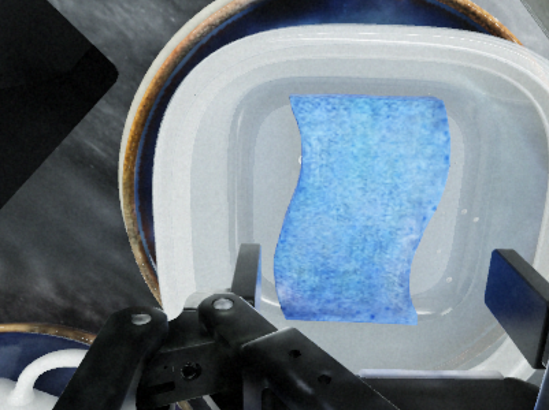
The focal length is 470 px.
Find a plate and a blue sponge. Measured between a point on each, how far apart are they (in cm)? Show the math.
Plate: at (169, 51), depth ≈ 22.0 cm
Blue sponge: at (325, 260), depth ≈ 23.2 cm
Difference in the image plane ≈ 12.3 cm
Depth difference = 23.2 - 22.0 = 1.2 cm
Total distance = √(difference in the image plane² + depth difference²) = √(12.3² + 1.2²) = 12.4 cm
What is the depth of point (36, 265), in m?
0.297
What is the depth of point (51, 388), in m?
0.319
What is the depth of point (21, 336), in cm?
29.9
